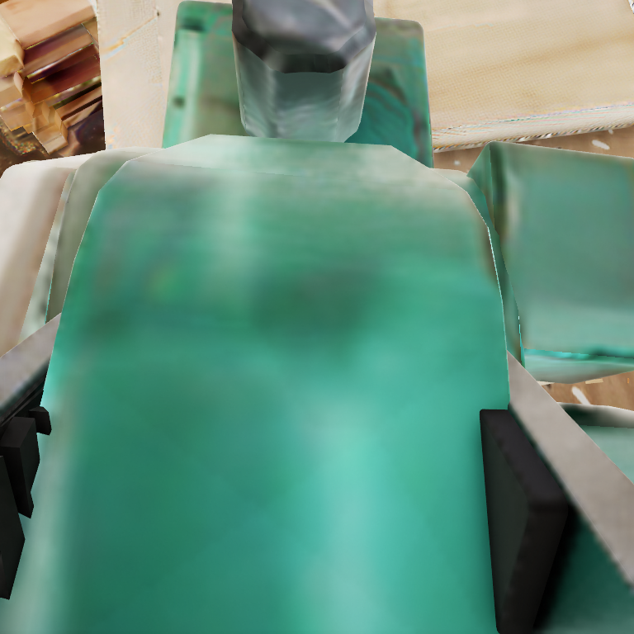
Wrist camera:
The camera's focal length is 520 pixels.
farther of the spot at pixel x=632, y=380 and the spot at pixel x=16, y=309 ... the spot at pixel x=632, y=380
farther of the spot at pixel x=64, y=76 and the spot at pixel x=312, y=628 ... the spot at pixel x=64, y=76
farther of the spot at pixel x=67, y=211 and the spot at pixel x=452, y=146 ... the spot at pixel x=452, y=146
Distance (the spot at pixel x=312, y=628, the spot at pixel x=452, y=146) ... 0.27 meters
